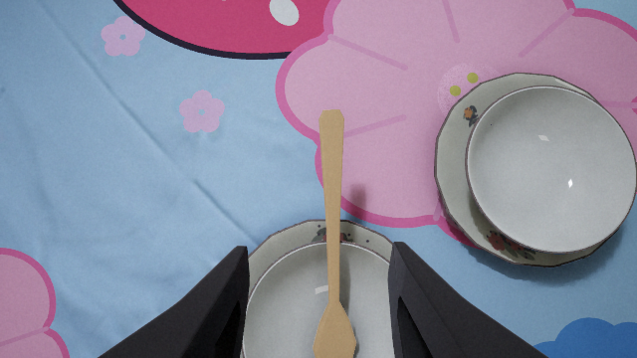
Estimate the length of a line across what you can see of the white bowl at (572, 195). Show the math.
Real size ≈ 9.1 cm
Edge pixels: (550, 85), (550, 253)
Apparent size = 253 - 85 = 168 px
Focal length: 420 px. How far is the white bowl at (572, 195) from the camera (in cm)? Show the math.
Depth = focal length * real size / apparent size = 420 * 9.1 / 168 = 22.8 cm
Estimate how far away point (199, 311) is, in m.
0.079
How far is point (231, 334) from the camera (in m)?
0.103
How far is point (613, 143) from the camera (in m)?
0.230
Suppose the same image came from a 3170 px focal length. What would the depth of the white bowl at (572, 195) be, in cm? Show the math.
Depth = focal length * real size / apparent size = 3170 * 9.1 / 168 = 171.7 cm
